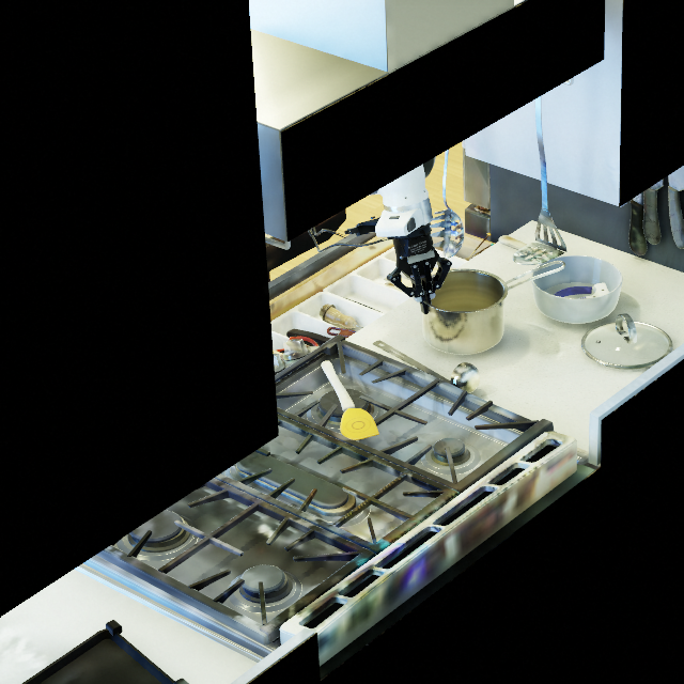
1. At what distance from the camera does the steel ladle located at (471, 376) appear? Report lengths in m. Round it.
4.4
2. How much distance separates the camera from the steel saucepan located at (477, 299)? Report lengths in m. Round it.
4.6
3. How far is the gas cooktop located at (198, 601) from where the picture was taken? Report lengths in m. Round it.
3.8
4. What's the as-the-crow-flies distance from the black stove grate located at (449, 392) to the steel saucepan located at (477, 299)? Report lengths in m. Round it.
0.3
